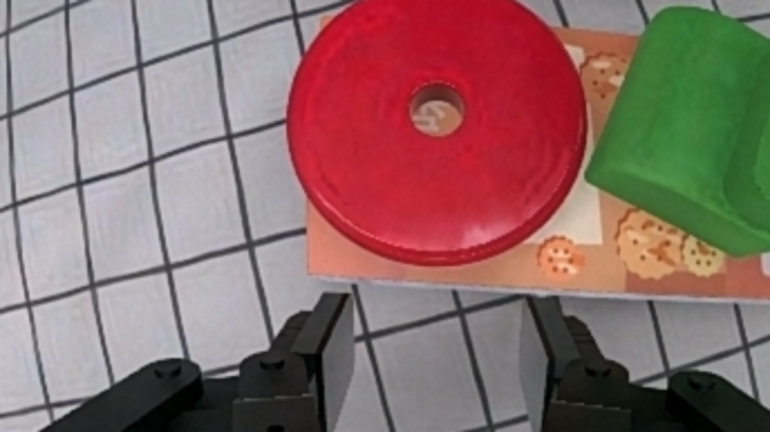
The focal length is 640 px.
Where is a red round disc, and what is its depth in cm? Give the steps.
Position in the image: (374, 57)
Edge pixels: (333, 227), (541, 19)
Span in the image = √((541 - 333)² + (227 - 19)²) = 294 px
True span ≈ 9.6 cm
Depth = focal length × true span / span in the image = 640 × 9.6 / 294 = 20.9 cm
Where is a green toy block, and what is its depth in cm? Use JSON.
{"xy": [706, 166], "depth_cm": 17.5}
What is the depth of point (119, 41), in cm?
26.9
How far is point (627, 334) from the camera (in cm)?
24.7
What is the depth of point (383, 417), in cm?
24.5
